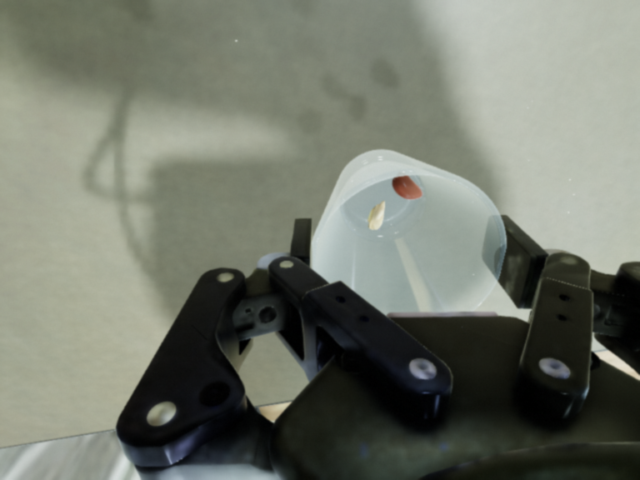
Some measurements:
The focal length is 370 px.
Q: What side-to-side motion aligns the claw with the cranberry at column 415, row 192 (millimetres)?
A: Right: 16 mm
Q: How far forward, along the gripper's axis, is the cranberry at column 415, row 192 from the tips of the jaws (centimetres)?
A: 3.1 cm
